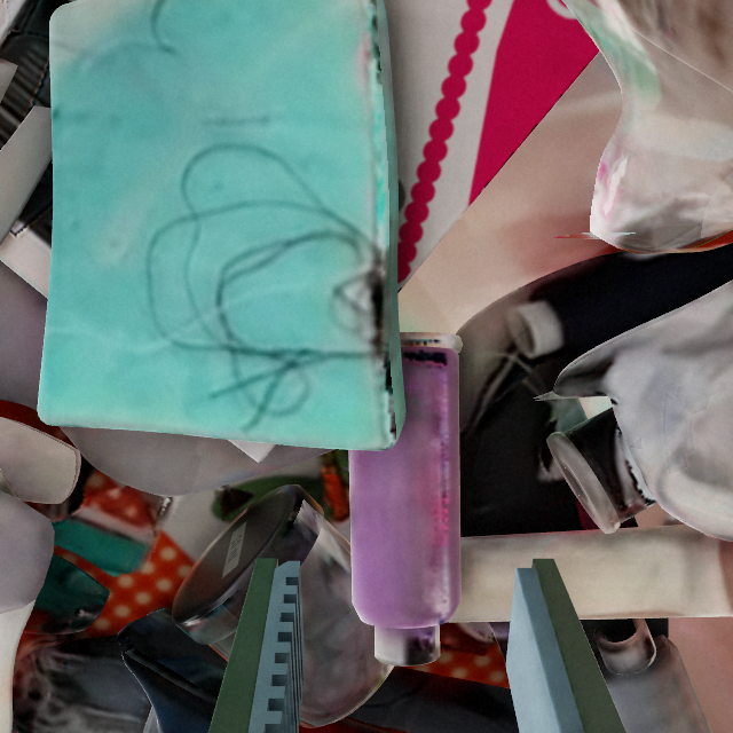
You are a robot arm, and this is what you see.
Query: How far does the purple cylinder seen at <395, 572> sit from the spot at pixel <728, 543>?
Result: Roughly 7.7 cm
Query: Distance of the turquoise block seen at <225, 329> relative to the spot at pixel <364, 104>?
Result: Roughly 4.6 cm
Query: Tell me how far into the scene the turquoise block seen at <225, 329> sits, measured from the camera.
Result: Roughly 13.8 cm
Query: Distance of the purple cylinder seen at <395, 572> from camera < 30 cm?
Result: Yes
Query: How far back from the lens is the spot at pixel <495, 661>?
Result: Roughly 21.9 cm
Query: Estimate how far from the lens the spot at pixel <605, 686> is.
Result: Roughly 10.4 cm
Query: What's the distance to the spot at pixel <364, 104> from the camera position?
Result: Roughly 12.6 cm
